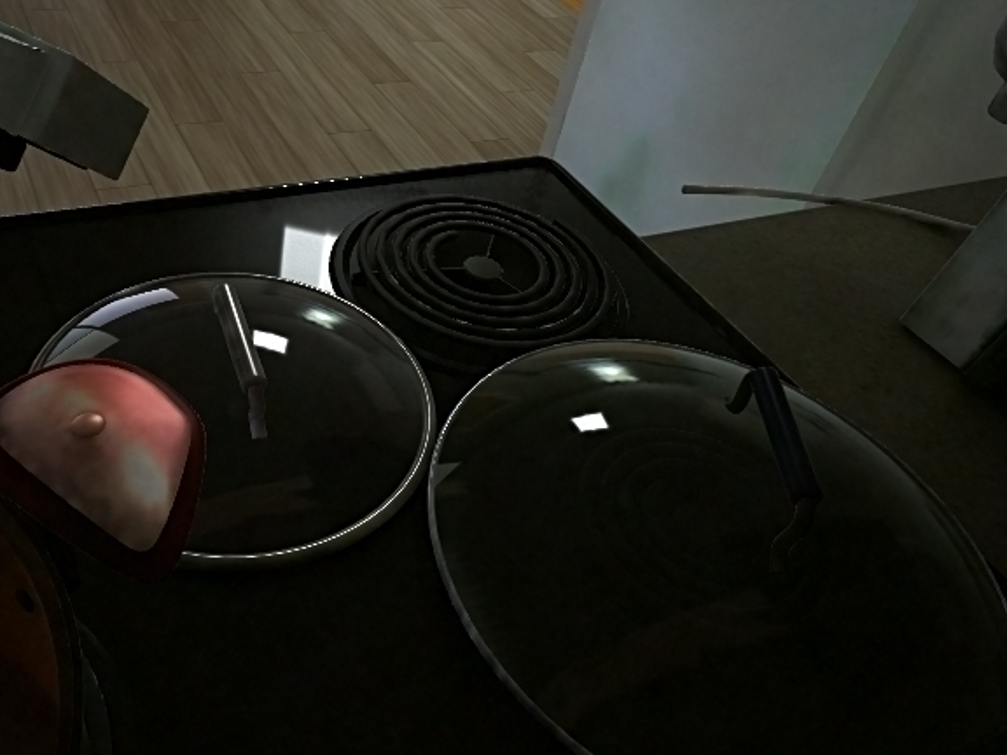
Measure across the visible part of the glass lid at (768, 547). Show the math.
Physical size ≈ 29.0 cm
Opposite edges: (434, 547), (975, 547)
Size in the image = 975 - 434 = 541 px
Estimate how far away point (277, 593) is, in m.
0.424
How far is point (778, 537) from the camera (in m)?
0.391
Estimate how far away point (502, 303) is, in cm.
60.0
